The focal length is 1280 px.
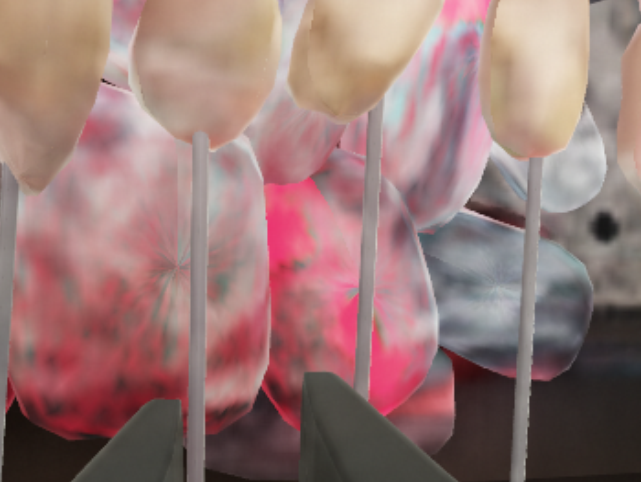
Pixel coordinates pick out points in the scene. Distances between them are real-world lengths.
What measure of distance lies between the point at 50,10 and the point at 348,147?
0.423 ft

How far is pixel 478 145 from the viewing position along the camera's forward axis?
23.9cm

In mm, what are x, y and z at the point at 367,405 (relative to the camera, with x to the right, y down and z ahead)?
(4, 13, 99)

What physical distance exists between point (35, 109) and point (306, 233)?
108mm

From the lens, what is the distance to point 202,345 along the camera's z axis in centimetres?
13.6

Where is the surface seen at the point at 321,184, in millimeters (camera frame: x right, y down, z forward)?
(0, -10, 224)

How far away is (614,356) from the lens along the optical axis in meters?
0.300

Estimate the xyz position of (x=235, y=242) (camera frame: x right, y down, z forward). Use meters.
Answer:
(-0.014, 0.000, 0.205)

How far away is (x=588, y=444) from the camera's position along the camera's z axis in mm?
298

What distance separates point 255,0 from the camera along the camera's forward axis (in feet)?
0.435

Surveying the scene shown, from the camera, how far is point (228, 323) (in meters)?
0.207

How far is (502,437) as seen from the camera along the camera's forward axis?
286 mm

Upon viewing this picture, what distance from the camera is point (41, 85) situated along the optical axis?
0.117 m

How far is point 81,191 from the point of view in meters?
0.193
